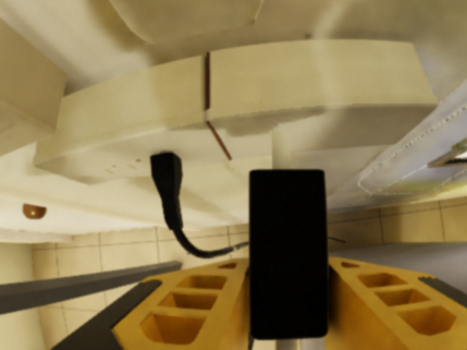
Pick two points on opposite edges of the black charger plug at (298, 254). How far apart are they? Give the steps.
Physical size ≈ 2.2 cm
Opposite edges: (249, 254), (328, 254)
Apparent size = 328 - 249 = 79 px
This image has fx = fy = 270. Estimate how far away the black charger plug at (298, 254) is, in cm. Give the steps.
Distance = focal length * physical size / apparent size = 270 * 2.2 / 79 = 7.5 cm
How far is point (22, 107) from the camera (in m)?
0.08
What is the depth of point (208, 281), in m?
0.07
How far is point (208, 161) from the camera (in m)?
0.18
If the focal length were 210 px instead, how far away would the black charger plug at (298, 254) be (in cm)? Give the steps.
Distance = focal length * physical size / apparent size = 210 * 2.2 / 79 = 5.8 cm
